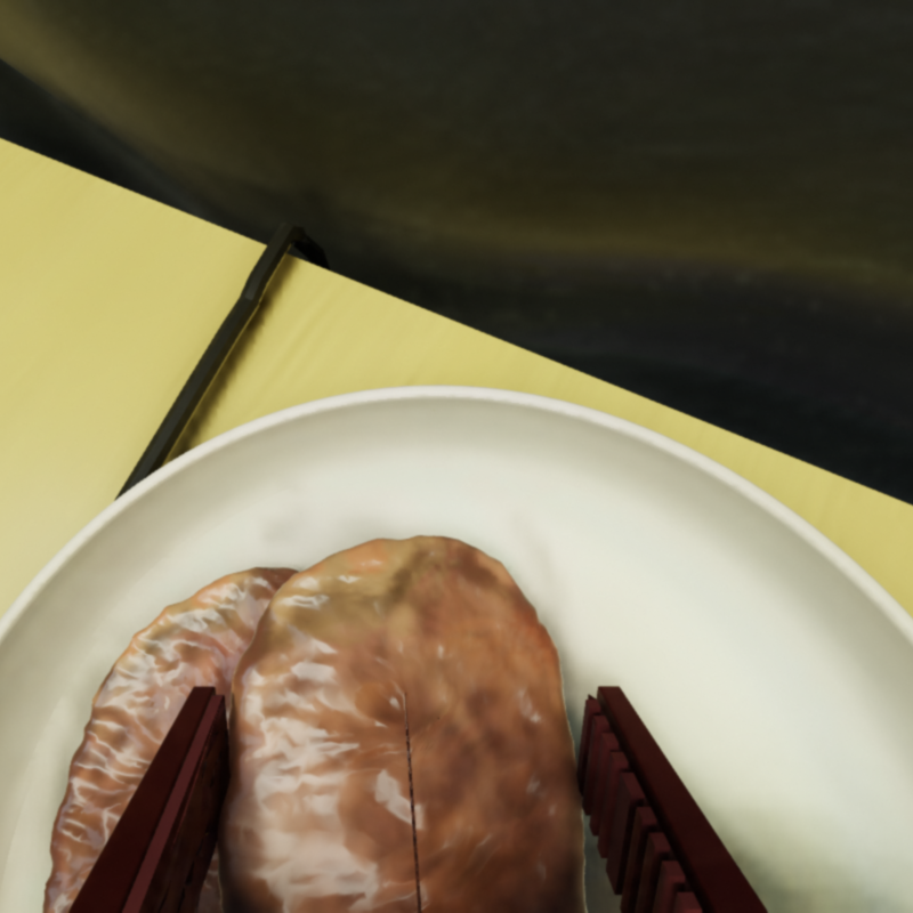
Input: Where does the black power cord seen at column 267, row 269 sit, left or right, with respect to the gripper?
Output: For the black power cord seen at column 267, row 269, it's left.
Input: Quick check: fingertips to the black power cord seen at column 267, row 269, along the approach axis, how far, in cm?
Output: Something like 10.6cm.
